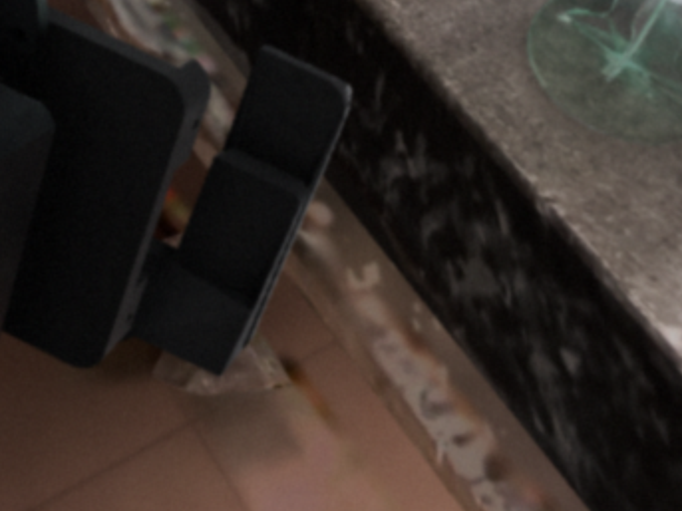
Work out which of pixel (237, 295) and pixel (154, 122) is closer to the camera. Answer: Pixel (154, 122).
Can you tell how much farther the camera is from pixel (621, 68) than from pixel (273, 185) in centimeters? Answer: 40.2 cm.
how far away is pixel (114, 106) from the camera in this shot
Measure in centimeters. Answer: 17.3 cm.
please estimate depth for pixel (90, 217)
Measure in centimeters. Answer: 18.3 cm.
